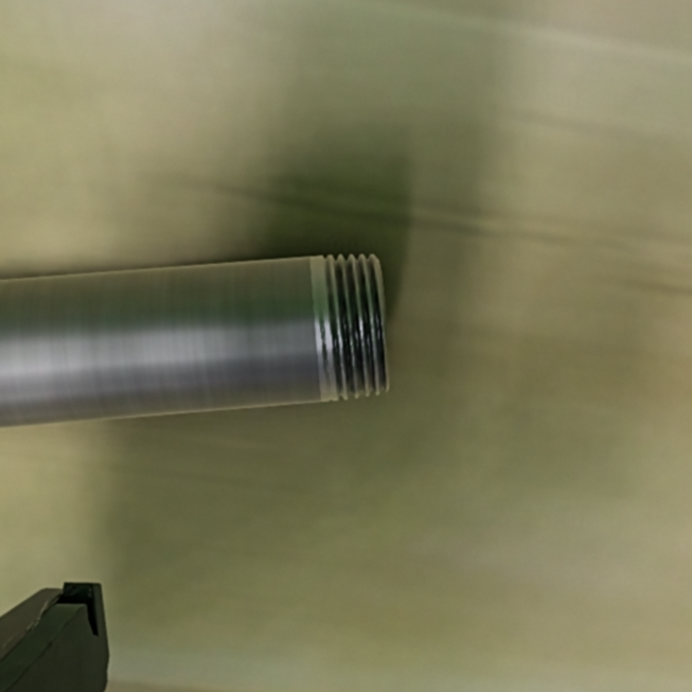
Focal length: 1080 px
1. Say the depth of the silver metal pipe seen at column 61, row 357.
Roughly 22.2 centimeters.
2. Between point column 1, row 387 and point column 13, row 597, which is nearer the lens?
I'd say point column 1, row 387.
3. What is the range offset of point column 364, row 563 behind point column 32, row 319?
by 4.9 centimeters
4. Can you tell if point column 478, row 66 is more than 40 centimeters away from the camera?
no
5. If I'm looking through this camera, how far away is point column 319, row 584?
Estimated at 27.2 centimeters.
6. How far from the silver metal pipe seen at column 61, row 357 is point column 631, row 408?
It's about 13.5 centimeters.
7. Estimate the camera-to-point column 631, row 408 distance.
Approximately 26.4 centimeters.
